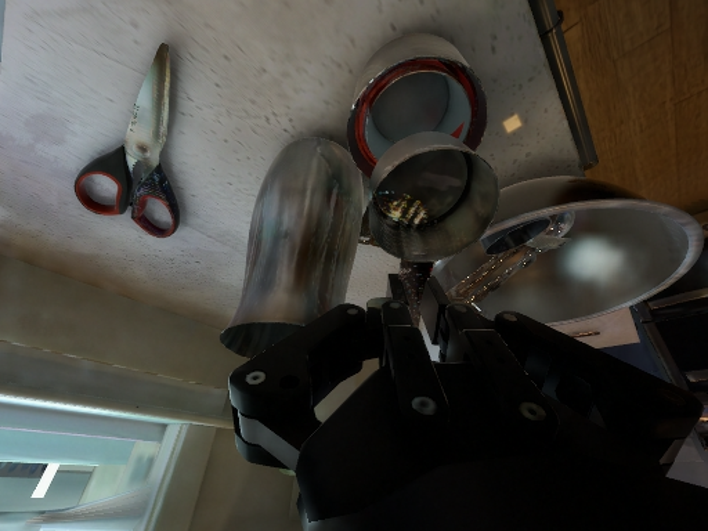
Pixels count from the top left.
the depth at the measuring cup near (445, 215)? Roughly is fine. 0.16 metres.
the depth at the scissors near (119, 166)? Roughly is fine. 0.26 metres.
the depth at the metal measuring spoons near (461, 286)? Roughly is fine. 0.29 metres.
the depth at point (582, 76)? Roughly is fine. 1.00 metres.
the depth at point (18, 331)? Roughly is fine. 0.40 metres.
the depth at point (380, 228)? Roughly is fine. 0.15 metres.
